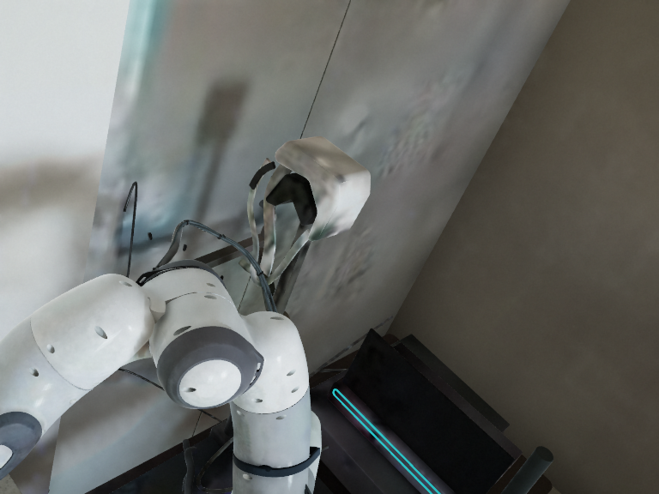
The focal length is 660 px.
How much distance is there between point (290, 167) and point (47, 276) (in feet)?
1.44

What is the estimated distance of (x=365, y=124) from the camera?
1.65m

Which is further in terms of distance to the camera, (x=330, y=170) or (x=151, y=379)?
(x=151, y=379)

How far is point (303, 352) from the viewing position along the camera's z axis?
0.87 m

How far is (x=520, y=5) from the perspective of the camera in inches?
73.34

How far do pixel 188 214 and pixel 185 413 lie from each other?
83.2 centimetres

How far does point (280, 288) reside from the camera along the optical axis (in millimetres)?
1233

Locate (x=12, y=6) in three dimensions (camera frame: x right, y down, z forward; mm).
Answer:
(-370, -281, 773)

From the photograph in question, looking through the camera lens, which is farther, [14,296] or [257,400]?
[14,296]

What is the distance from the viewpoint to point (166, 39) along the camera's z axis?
103.7 centimetres

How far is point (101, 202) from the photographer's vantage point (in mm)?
1161

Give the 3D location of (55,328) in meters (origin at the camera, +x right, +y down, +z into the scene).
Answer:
(-0.296, 0.088, 0.716)

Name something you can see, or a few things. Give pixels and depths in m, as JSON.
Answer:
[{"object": "black equipment", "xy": [383, 395], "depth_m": 1.484}]

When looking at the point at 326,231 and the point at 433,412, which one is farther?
the point at 433,412

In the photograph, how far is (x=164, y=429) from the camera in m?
1.92

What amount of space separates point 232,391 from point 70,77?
478 millimetres

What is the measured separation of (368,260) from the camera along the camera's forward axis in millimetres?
2247

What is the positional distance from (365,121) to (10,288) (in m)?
0.92
